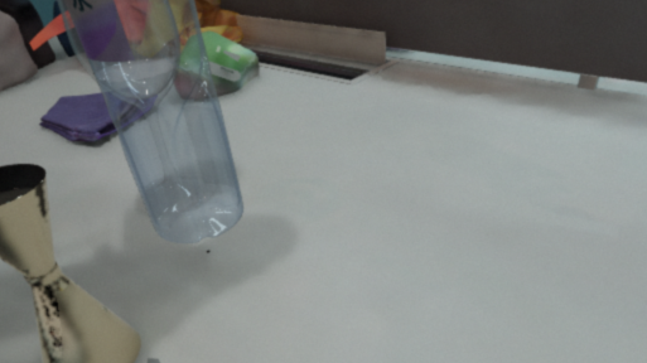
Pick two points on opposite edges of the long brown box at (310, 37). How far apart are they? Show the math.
Real size ≈ 6.4 cm
Endpoints: (308, 59), (312, 24)
Size in pixels = √((312 − 308)² + (59 − 24)²) = 35 px
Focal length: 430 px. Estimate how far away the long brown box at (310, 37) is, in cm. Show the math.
Depth = focal length × real size ÷ size in pixels = 430 × 6.4 ÷ 35 = 78.6 cm
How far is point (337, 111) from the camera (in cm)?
57.3
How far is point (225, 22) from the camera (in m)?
0.924
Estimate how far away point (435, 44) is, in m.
0.704
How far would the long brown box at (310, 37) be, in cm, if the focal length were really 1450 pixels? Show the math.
Depth = focal length × real size ÷ size in pixels = 1450 × 6.4 ÷ 35 = 265.1 cm
